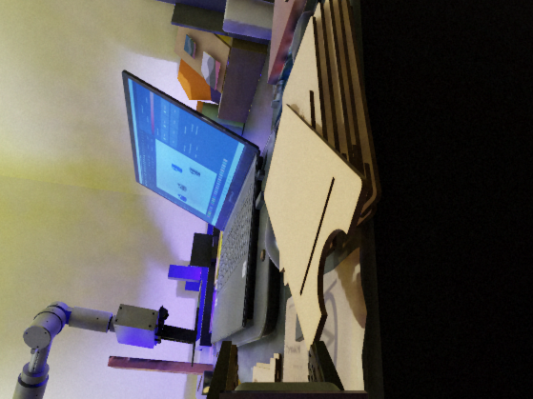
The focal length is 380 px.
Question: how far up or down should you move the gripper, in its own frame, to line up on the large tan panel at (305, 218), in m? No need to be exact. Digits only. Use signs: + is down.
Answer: -0.05

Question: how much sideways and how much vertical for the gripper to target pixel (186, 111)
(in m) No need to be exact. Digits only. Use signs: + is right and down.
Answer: (-0.11, -0.13)

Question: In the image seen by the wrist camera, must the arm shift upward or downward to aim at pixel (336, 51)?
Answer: up

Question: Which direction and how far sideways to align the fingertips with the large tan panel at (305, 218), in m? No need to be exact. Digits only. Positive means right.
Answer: +0.02

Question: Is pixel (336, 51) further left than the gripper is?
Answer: no

